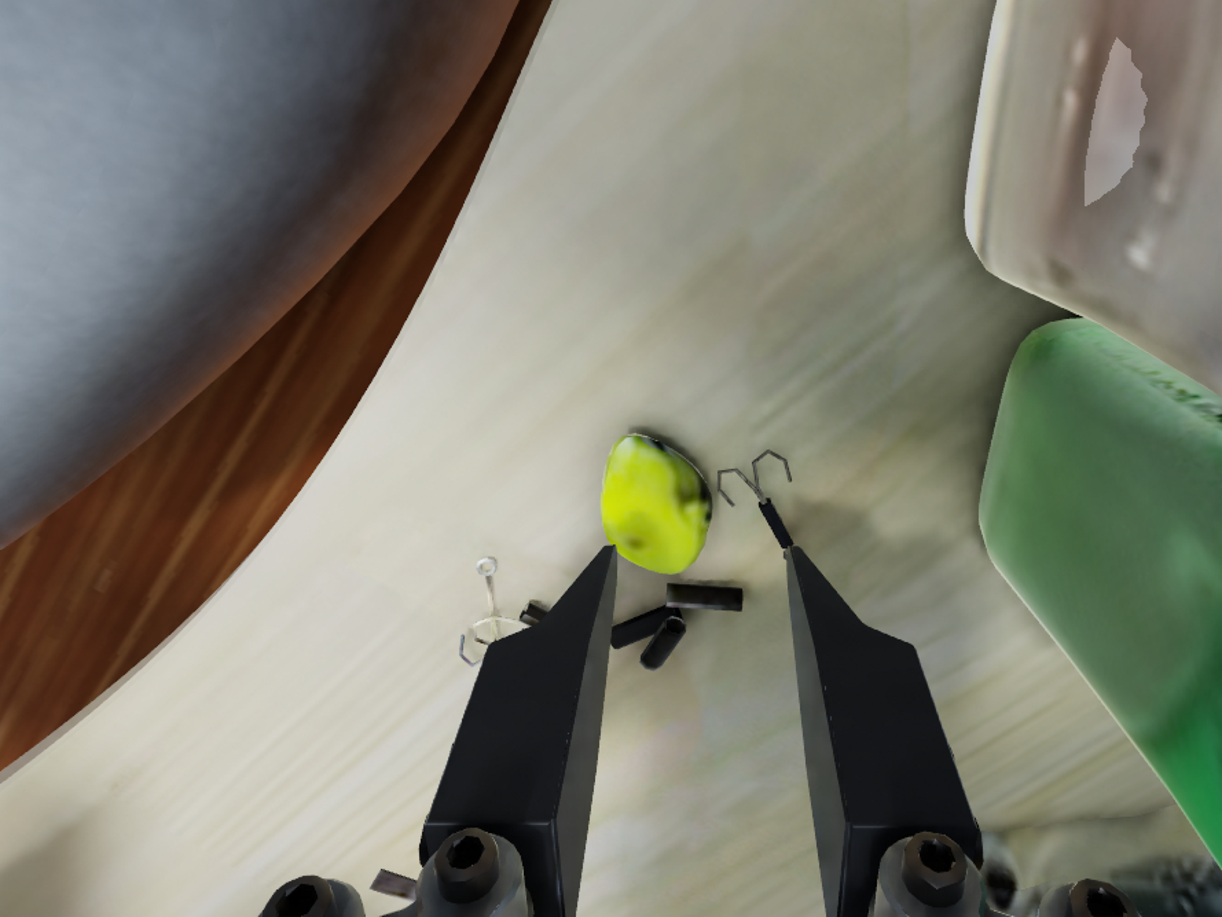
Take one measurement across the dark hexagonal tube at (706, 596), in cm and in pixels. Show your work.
Actual size ≈ 1.6 cm
Edge pixels: (666, 594), (743, 599)
Apparent size = √((743 − 666)² + (599 − 594)²) = 77 px
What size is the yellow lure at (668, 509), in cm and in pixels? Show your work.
Actual size ≈ 2.3 cm
Edge pixels: (602, 490), (710, 521)
Apparent size = √((710 − 602)² + (521 − 490)²) = 112 px
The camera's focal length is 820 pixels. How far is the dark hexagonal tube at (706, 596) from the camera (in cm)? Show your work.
Depth = focal length × actual size ÷ apparent size = 820 × 1.6 ÷ 77 = 17.0 cm
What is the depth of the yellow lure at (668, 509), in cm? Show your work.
Depth = focal length × actual size ÷ apparent size = 820 × 2.3 ÷ 112 = 16.8 cm
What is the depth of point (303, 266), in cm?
25.4
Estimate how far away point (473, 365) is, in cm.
15.9
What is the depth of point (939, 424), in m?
0.165
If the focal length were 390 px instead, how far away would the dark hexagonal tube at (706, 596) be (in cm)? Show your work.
Depth = focal length × actual size ÷ apparent size = 390 × 1.6 ÷ 77 = 8.1 cm
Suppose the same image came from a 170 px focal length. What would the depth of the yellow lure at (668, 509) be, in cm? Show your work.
Depth = focal length × actual size ÷ apparent size = 170 × 2.3 ÷ 112 = 3.5 cm
